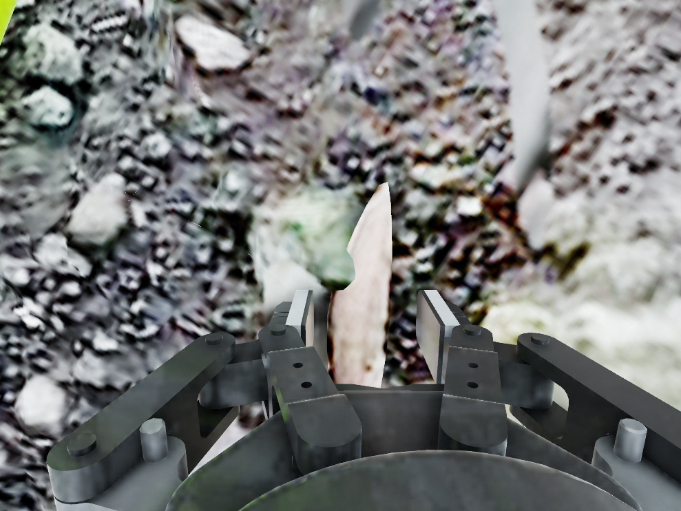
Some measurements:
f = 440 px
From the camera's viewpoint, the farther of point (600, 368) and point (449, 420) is point (600, 368).
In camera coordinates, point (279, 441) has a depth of 8.9 centimetres.
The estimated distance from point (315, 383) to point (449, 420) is 3.1 centimetres.
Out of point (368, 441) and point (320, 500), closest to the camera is point (320, 500).
